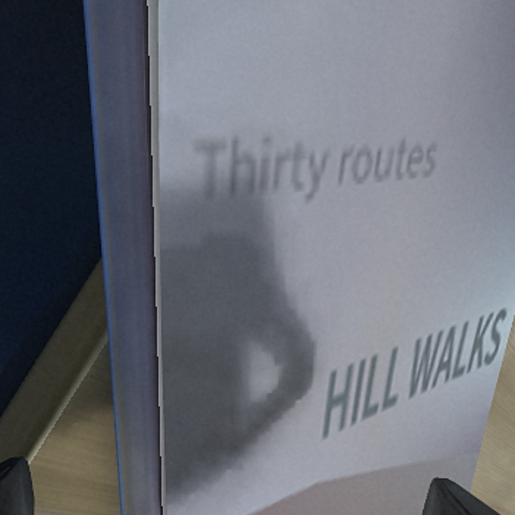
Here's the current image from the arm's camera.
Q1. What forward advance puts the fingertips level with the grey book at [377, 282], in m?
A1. 0.051

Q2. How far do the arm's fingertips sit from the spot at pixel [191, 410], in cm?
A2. 2.0

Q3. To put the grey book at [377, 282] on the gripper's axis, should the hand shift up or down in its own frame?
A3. up

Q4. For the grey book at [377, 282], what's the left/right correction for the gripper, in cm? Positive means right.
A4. 3.9

